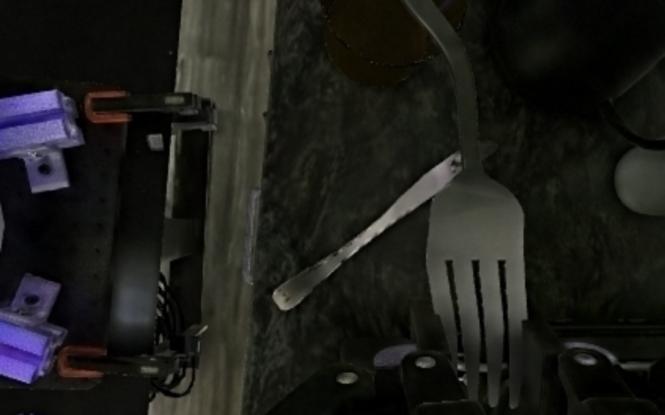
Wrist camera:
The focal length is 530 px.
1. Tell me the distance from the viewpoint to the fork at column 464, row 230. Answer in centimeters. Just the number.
15.5
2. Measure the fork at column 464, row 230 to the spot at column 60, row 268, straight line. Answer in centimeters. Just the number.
49.8
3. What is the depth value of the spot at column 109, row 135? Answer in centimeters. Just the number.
55.5
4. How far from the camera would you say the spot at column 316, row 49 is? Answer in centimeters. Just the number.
47.0
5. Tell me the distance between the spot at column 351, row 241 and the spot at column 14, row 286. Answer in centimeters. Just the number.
33.9
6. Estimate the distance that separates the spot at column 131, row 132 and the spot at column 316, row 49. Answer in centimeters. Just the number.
22.7
